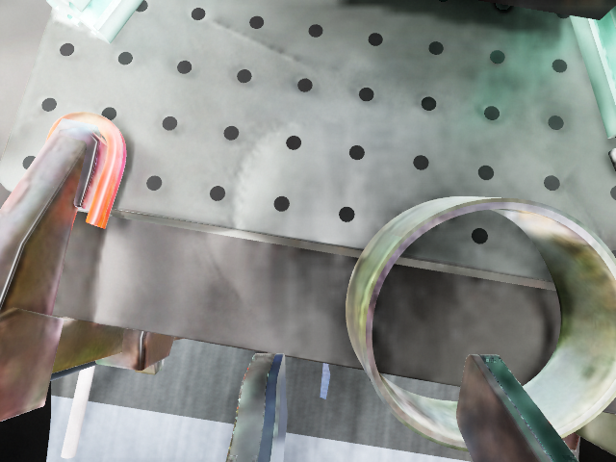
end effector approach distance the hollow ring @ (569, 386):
0.023 m
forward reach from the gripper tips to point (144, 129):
0.079 m
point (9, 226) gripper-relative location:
left 0.108 m, then up 0.027 m, then forward 0.034 m
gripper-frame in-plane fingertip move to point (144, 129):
left 0.081 m, then up 0.051 m
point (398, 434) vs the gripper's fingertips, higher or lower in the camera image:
lower
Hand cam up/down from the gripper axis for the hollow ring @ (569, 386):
down
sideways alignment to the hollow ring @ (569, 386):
right 0.073 m
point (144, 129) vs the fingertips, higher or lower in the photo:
higher
